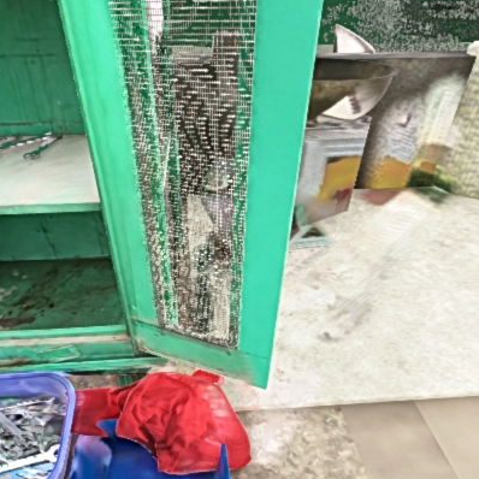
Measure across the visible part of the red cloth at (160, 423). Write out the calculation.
Actual span ≈ 29.3 cm
Edges: (69, 428), (239, 419)
Span in the image = √((239 - 69)² + (428 - 419)²) = 170 px
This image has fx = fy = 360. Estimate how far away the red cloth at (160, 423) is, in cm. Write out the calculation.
Depth = focal length · actual span / span in the image = 360 · 29.3 / 170 = 62.0 cm
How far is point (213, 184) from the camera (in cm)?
92.4
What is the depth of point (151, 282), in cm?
55.1
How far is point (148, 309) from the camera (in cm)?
59.6
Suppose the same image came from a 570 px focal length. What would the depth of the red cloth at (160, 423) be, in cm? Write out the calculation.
Depth = focal length · actual span / span in the image = 570 · 29.3 / 170 = 98.2 cm
